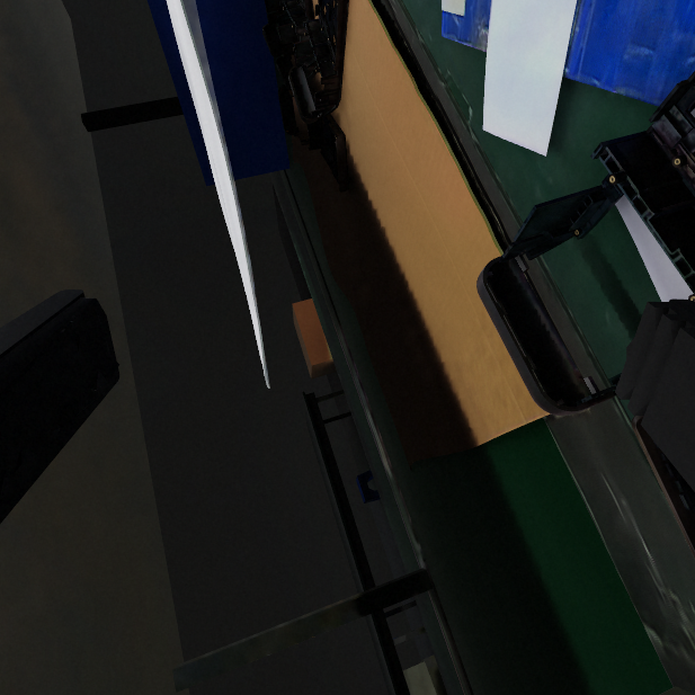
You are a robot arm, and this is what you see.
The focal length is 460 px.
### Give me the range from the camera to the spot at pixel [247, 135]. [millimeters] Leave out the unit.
1078

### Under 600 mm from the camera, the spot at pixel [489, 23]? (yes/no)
yes

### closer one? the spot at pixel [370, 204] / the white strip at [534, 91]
white strip at [534, 91]

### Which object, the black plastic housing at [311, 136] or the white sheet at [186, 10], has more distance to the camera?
black plastic housing

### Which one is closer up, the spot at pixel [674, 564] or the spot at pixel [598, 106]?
spot at pixel [598, 106]

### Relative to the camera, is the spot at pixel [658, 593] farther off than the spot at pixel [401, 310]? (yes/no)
no

